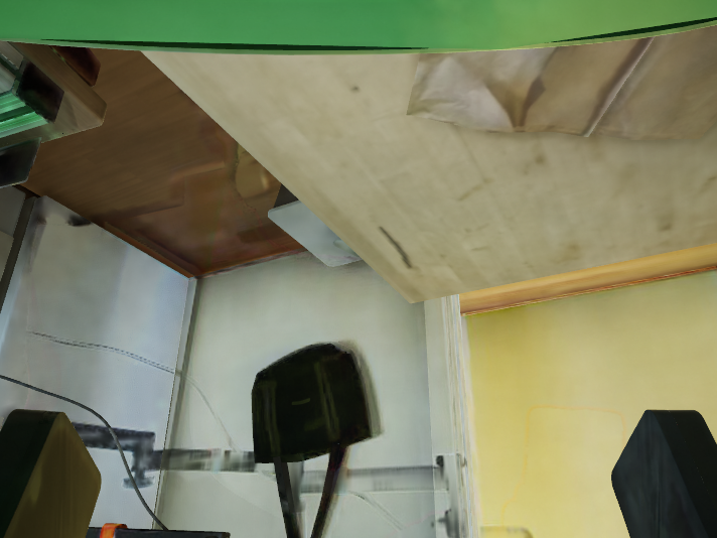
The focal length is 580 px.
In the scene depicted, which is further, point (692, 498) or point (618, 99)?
point (618, 99)

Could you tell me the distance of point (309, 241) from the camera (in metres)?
1.95

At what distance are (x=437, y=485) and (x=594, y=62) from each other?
1533 millimetres

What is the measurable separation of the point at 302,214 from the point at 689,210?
140.6 cm

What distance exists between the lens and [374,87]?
352 millimetres

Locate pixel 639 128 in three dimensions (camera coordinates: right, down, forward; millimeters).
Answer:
(181, -90, 374)

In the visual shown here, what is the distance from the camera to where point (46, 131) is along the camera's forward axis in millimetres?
566

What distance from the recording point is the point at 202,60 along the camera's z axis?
33.5 centimetres

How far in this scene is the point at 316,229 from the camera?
73.91 inches

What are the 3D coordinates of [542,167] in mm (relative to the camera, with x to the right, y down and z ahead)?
(133, -73, 421)

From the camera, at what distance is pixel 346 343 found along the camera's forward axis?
2.04m

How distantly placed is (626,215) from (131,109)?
1492 mm

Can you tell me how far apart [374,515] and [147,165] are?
1.29m

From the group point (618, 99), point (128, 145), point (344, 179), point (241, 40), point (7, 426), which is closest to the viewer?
point (241, 40)

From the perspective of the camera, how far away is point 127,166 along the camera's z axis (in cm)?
186.1

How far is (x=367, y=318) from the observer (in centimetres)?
204.4

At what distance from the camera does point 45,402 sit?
1789 millimetres

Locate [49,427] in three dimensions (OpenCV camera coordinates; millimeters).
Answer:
(-43, 22, 82)

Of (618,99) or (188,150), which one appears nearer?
(618,99)

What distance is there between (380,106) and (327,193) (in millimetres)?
103

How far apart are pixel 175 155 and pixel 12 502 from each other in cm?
185.4

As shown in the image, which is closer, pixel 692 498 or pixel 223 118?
pixel 692 498

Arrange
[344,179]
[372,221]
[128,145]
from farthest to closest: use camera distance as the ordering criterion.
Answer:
[128,145] > [372,221] > [344,179]
